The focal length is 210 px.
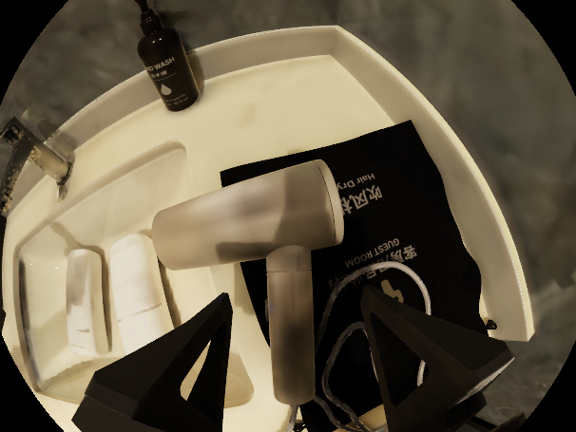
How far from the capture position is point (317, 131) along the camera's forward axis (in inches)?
9.94

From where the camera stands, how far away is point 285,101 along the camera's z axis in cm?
27.3

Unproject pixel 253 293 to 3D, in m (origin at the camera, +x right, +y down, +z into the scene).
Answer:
(-0.032, 0.071, 0.186)

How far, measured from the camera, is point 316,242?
153 millimetres

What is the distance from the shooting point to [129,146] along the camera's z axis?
25.2 centimetres

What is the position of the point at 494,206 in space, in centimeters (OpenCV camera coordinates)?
(21.8, -1.1, 15.1)

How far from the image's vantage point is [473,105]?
14.1cm

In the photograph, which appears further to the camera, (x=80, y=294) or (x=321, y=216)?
(x=80, y=294)

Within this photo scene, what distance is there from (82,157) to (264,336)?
42.5cm

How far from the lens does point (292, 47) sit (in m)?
0.30

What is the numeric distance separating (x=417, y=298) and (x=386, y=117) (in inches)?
9.64

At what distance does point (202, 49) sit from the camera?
0.801ft

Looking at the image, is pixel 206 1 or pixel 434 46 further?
pixel 206 1

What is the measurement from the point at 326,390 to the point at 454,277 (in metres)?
0.18

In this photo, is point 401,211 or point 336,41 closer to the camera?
point 401,211

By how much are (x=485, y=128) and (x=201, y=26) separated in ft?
1.27

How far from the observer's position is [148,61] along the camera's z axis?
17.5 cm
